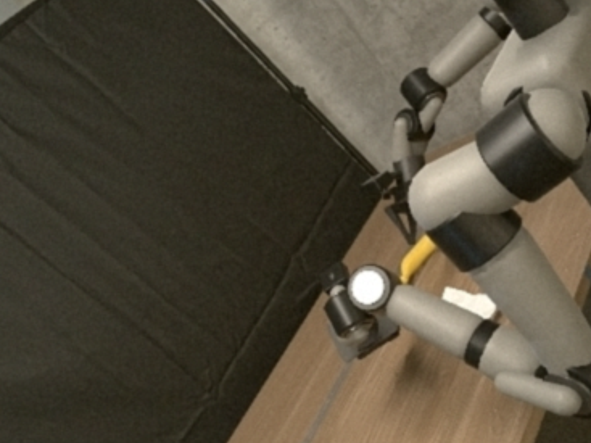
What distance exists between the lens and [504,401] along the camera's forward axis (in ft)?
3.582

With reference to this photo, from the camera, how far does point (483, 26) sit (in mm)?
1298

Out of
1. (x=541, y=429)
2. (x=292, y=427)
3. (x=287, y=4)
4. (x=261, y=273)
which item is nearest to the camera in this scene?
(x=292, y=427)

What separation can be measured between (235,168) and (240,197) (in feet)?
0.231

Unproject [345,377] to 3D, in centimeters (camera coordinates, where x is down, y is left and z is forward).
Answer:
(28.8, -9.2, 145.4)

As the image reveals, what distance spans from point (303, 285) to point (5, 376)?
72.1 centimetres

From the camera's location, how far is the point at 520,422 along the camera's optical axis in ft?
3.401

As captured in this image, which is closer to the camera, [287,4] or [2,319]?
[2,319]

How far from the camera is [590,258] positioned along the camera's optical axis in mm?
1222

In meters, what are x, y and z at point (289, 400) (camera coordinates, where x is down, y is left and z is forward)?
(0.349, 0.012, 1.539)

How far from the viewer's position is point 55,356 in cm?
143.7

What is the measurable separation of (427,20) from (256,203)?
565 mm

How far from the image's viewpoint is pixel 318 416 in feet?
4.640

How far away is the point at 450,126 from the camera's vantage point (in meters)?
1.970

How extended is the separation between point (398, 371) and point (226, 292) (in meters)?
0.501

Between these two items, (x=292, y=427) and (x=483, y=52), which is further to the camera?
(x=292, y=427)

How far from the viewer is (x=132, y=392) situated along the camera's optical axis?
1.503 meters

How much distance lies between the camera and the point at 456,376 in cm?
121.8

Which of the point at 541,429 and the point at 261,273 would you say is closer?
the point at 261,273

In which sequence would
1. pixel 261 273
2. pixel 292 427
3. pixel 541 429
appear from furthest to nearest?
1. pixel 541 429
2. pixel 261 273
3. pixel 292 427

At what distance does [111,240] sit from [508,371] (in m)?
0.902

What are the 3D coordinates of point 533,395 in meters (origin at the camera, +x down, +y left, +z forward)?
(0.199, -0.272, 0.896)

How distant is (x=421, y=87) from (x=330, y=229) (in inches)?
27.22
